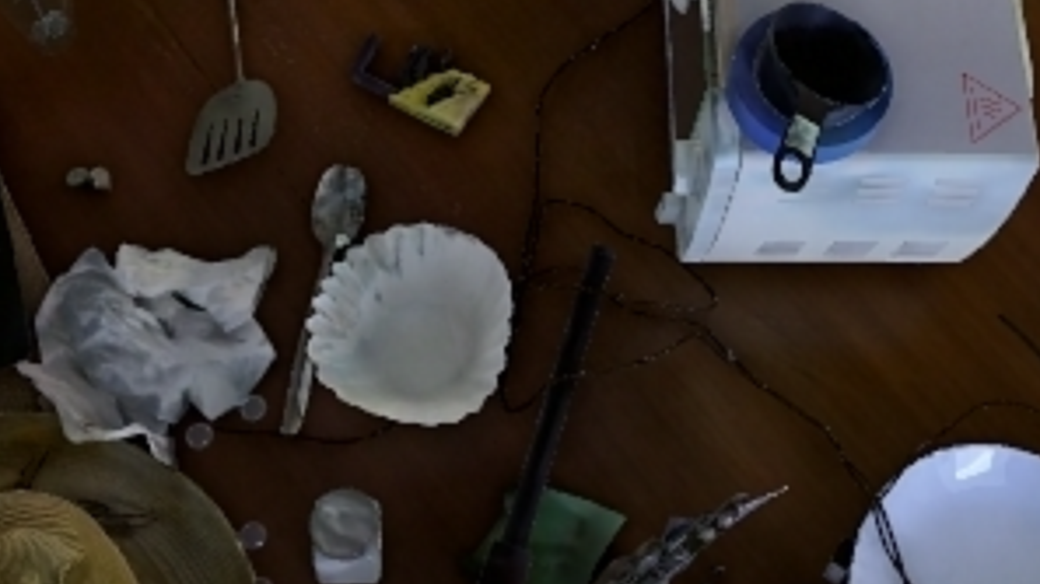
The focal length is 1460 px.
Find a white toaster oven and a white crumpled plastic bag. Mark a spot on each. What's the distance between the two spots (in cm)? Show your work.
White toaster oven: pixel (957, 50), depth ~ 101.8 cm
White crumpled plastic bag: pixel (162, 347), depth ~ 104.9 cm
Difference in the image plane ~ 60.1 cm
Depth difference = 104.9 - 101.8 = 3.1 cm
Total distance = sqrt(difference in the image plane**2 + depth difference**2) = sqrt(60.1**2 + 3.1**2) = 60.2 cm
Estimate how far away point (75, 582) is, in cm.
86.9
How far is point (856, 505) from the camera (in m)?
1.080
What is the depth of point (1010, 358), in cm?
114.4
